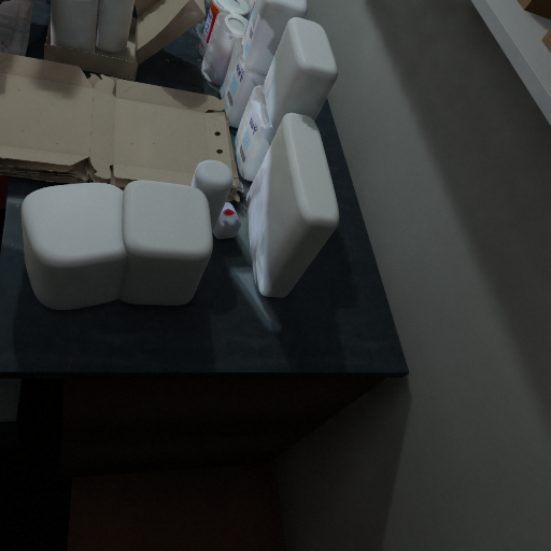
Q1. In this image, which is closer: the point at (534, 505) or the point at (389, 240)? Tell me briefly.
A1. The point at (534, 505) is nearer.

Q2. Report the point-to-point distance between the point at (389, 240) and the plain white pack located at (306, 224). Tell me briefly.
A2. The distance is about 18.9 in.

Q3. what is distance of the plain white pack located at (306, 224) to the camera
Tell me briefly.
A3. The plain white pack located at (306, 224) sits about 37.5 in away.

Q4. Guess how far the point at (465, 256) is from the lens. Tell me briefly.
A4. Looks like 42.7 in.

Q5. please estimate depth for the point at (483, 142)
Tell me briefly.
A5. 41.7 in, roughly.

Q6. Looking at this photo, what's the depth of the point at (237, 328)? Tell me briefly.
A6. About 43.3 in.

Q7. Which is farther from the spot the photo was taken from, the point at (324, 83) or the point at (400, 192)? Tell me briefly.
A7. My answer is the point at (400, 192).

